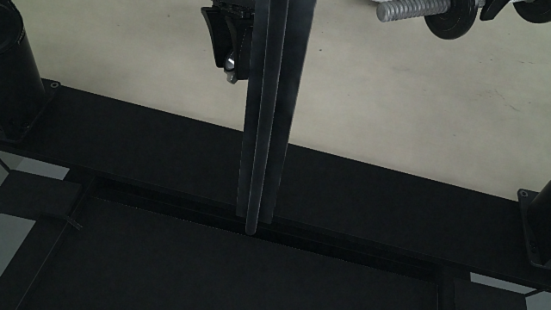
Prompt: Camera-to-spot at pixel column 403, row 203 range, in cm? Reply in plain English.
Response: That's 52.3 cm.

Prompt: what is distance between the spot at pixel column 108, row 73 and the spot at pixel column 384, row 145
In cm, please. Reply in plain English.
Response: About 37.3 cm.

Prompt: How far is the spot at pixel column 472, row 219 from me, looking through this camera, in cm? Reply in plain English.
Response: Roughly 52.0 cm.

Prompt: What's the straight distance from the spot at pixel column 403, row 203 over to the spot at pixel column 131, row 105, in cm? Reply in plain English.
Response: The distance is about 32.9 cm.

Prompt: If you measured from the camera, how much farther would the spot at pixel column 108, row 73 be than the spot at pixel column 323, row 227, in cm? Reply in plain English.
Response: Roughly 15.1 cm.

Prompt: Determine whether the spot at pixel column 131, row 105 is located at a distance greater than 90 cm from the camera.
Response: Nope.

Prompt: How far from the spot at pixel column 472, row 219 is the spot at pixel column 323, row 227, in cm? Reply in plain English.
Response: ~16.5 cm

